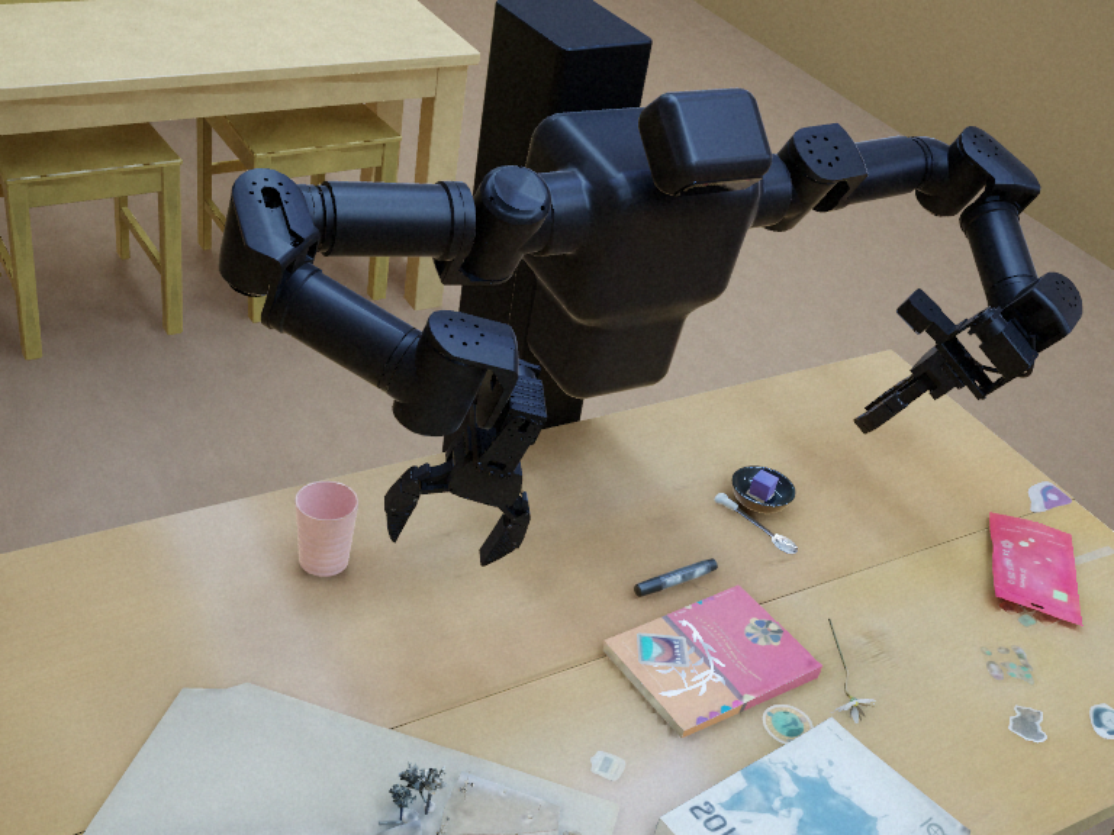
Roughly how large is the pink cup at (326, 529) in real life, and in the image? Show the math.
Real size ≈ 12.2 cm
Edge pixels: (326, 481), (326, 576)
Size in the image = 576 - 481 = 95 px
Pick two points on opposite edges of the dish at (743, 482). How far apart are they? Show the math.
Real size ≈ 9.4 cm
Edge pixels: (731, 479), (793, 500)
Size in the image = √((793 - 731)² + (500 - 479)²) = 65 px
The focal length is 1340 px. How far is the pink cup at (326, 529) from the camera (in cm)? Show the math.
Depth = focal length · real size / size in the image = 1340 · 12.2 / 95 = 172.1 cm
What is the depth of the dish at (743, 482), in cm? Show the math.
Depth = focal length · real size / size in the image = 1340 · 9.4 / 65 = 193.8 cm
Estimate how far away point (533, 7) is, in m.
1.800
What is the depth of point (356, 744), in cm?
150.0
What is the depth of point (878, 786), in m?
1.522
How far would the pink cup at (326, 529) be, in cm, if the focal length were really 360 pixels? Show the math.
Depth = focal length · real size / size in the image = 360 · 12.2 / 95 = 46.2 cm
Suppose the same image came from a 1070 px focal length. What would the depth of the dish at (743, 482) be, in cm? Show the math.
Depth = focal length · real size / size in the image = 1070 · 9.4 / 65 = 154.7 cm
